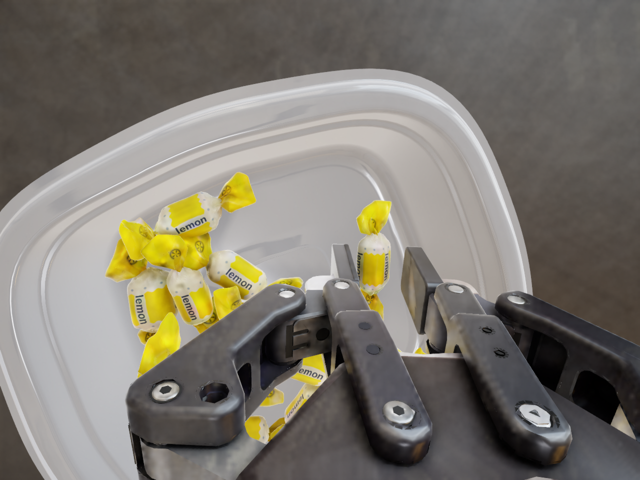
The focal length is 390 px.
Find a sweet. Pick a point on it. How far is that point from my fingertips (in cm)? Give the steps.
Where the fingertips would meet: pixel (374, 265), depth: about 17.3 cm
Sweet: pixel (370, 220), depth: about 16.9 cm
Forward = object depth - fingertip depth = 16.9 - 17.3 = -0.4 cm
Right of the fingertips: about -0.2 cm
Down from the fingertips: about -2.0 cm
Total distance = sqrt(forward^2 + right^2 + down^2) = sqrt((-0.4)^2 + (-0.2)^2 + (-2.0)^2) = 2.0 cm
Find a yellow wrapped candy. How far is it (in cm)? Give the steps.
Location: (180, 215)
Edges: (124, 243), (252, 189)
Size in the image = sqrt((252 - 124)^2 + (243 - 189)^2) = 139 px
Real size: about 5.1 cm
Depth = focal length * real size / size in the image = 390 * 5.1 / 139 = 14.3 cm
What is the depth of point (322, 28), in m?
0.163
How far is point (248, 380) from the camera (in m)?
0.104
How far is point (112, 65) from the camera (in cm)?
15.1
